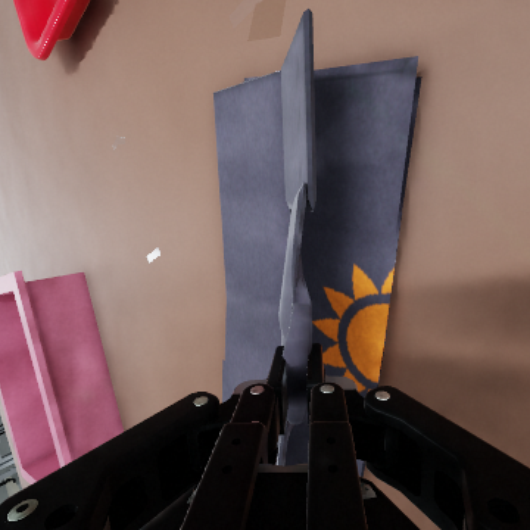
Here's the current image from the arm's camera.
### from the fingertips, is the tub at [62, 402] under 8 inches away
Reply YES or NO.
NO

